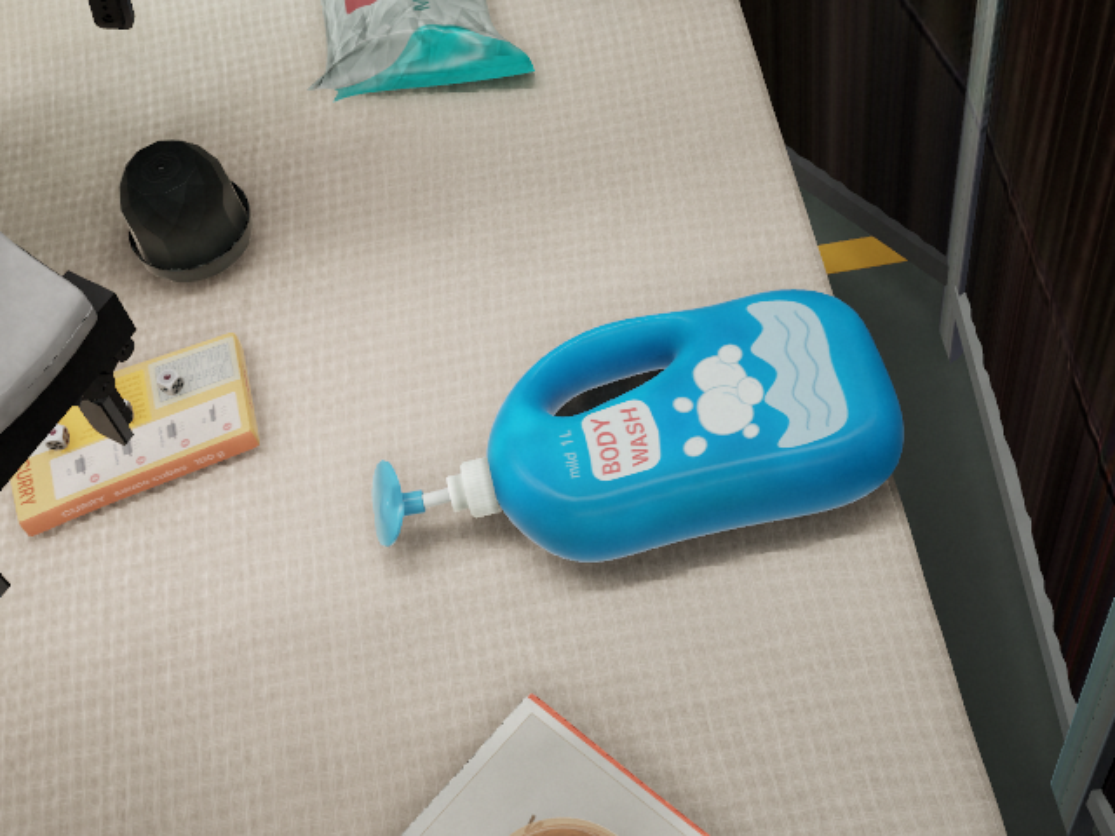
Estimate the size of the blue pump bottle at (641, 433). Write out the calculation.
Physical span: about 22.4 cm
Edges: (489, 468), (890, 377)
Span in the image = sqrt((890 - 489)^2 + (468 - 377)^2) = 411 px
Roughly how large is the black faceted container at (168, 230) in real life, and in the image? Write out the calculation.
Physical span: about 8.2 cm
Edges: (149, 144), (208, 262)
Span in the image = sqrt((208 - 149)^2 + (262 - 144)^2) = 132 px
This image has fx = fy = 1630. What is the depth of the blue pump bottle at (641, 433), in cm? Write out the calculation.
Distance = focal length * physical span / span in the image = 1630 * 22.4 / 411 = 88.8 cm
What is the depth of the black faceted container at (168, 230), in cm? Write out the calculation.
Distance = focal length * physical span / span in the image = 1630 * 8.2 / 132 = 101.3 cm
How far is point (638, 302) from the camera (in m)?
1.006
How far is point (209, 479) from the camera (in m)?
0.976
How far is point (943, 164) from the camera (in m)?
1.649
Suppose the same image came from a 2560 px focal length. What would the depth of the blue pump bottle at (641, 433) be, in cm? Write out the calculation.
Distance = focal length * physical span / span in the image = 2560 * 22.4 / 411 = 139.5 cm
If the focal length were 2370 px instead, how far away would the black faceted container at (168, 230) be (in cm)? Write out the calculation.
Distance = focal length * physical span / span in the image = 2370 * 8.2 / 132 = 147.2 cm
